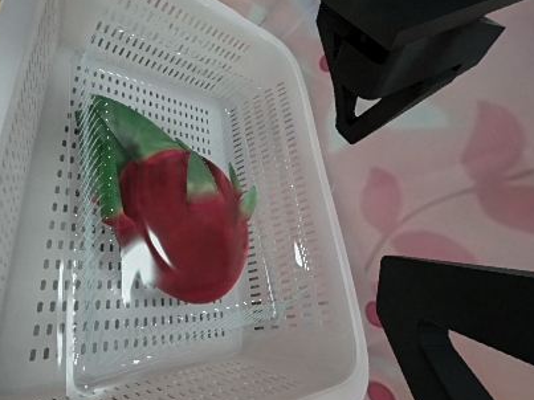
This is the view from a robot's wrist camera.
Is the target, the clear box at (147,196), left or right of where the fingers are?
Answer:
left
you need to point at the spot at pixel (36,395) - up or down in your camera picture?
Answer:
down
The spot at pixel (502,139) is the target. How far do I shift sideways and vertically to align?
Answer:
right 19.7 cm, then up 2.3 cm
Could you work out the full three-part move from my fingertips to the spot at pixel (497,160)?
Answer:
right 19.4 cm, then up 0.9 cm, then forward 14.2 cm
